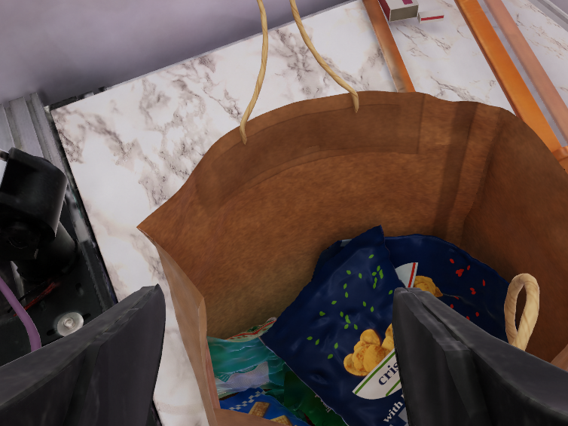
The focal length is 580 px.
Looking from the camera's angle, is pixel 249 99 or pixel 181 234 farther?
pixel 249 99

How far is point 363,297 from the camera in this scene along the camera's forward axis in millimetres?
452

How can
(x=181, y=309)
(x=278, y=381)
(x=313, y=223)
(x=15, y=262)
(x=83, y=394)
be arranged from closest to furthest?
(x=83, y=394) < (x=181, y=309) < (x=313, y=223) < (x=278, y=381) < (x=15, y=262)

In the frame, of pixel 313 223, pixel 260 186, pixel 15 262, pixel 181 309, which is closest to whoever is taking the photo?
pixel 181 309

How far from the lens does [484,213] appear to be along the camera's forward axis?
430 millimetres

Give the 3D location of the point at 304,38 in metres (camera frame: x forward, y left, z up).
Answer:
(0.352, -0.013, 0.105)

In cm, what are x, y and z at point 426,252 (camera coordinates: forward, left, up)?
(46.2, -11.3, -3.1)

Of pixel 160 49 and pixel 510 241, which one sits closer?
pixel 510 241

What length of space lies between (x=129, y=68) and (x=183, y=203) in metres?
0.587

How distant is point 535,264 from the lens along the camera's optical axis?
380 mm

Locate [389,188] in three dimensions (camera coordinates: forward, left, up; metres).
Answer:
(0.428, -0.078, 0.018)

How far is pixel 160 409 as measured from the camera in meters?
0.555

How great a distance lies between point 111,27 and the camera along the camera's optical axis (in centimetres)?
80.3

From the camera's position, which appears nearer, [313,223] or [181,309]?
[181,309]

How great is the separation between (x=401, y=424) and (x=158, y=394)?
0.789 feet

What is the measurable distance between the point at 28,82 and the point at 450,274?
2.118 feet

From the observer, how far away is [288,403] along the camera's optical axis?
0.527 metres

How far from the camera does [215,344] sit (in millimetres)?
432

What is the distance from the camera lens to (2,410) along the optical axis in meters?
0.074

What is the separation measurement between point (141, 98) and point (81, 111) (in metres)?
0.082

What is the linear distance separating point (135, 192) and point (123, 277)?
0.382 ft

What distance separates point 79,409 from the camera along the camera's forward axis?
9.4cm

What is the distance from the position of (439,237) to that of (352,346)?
10.9 cm
